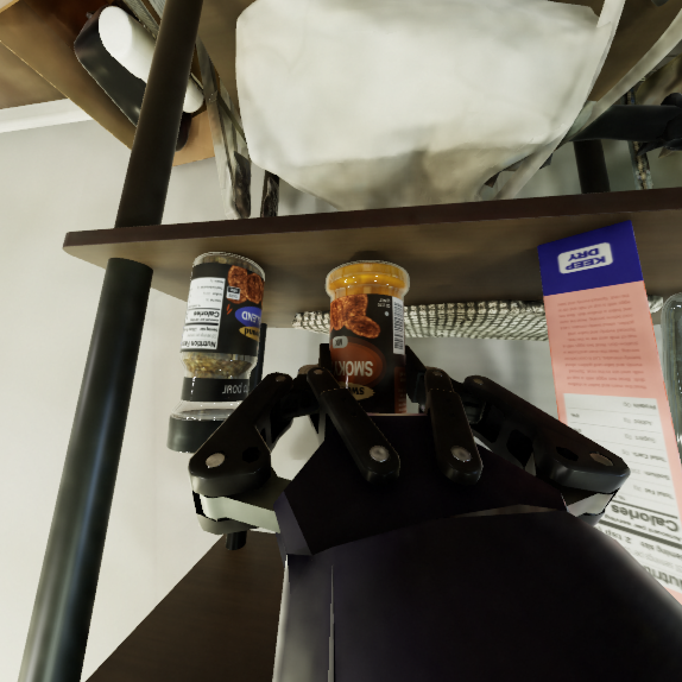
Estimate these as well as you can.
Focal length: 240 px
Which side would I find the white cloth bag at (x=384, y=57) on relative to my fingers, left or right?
The lateral correction needed for the white cloth bag at (x=384, y=57) is to the right.
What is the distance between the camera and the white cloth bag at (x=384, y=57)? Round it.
The white cloth bag at (x=384, y=57) has a depth from the camera of 0.25 meters.
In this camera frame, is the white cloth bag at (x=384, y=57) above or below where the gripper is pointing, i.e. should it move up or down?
To point right at the white cloth bag at (x=384, y=57), the image-frame shift for the gripper is up.
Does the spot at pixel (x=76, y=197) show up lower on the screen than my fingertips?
No.
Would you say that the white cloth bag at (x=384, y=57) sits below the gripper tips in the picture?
No.
